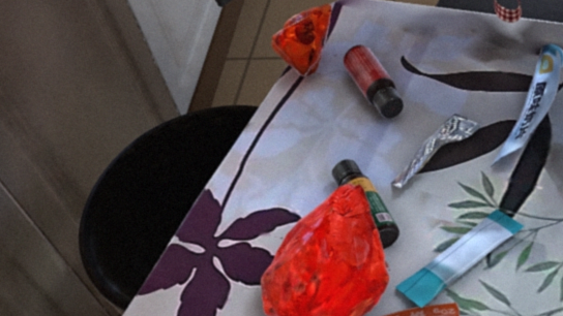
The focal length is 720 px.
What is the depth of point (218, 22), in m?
1.569
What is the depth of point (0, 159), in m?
0.861
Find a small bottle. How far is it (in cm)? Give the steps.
Location: (373, 72)
Edges: (355, 82), (380, 64)
Size in pixels = sqrt((380 - 355)**2 + (82 - 64)**2) = 31 px
Actual size ~ 2.5 cm
Distance = focal length * actual size / size in pixels = 720 * 2.5 / 31 = 58.1 cm
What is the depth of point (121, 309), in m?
0.725
